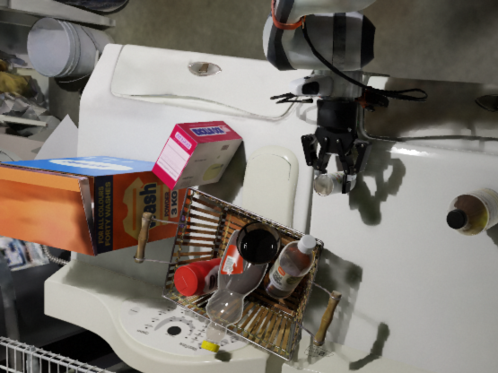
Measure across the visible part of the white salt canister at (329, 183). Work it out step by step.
True size ≈ 5.5 cm
Endpoints: (313, 186), (342, 182)
Apparent size = √((342 − 313)² + (186 − 182)²) = 29 px
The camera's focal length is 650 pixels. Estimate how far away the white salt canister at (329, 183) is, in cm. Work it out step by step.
Distance from the camera = focal length × true size / apparent size = 650 × 5.5 / 29 = 123.3 cm
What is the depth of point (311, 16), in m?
1.027
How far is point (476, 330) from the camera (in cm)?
120.1
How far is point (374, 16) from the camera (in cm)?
220.9
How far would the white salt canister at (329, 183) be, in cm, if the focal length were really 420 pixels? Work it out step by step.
Distance from the camera = focal length × true size / apparent size = 420 × 5.5 / 29 = 79.7 cm
